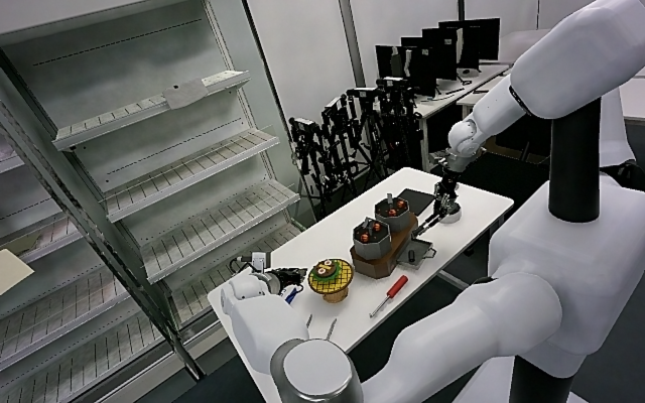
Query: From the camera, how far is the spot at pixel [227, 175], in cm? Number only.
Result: 201.9
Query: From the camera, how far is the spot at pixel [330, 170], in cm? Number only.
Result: 205.3
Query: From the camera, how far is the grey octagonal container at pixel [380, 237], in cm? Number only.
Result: 115.3
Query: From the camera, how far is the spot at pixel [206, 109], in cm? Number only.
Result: 183.6
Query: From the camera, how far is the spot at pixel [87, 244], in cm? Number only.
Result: 170.8
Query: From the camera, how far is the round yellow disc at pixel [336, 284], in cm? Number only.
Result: 107.4
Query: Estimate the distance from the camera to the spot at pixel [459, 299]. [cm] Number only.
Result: 51.8
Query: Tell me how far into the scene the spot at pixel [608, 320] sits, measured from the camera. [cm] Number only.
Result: 52.1
